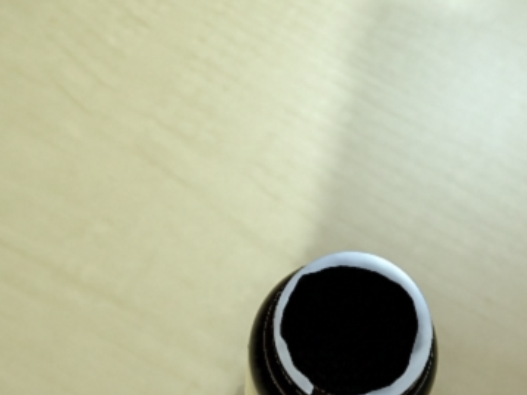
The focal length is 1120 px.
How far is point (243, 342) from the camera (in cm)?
33.8
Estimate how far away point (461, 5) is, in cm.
39.5
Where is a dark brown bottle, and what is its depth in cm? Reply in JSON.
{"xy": [333, 386], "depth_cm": 33.0}
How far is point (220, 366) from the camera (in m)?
0.334
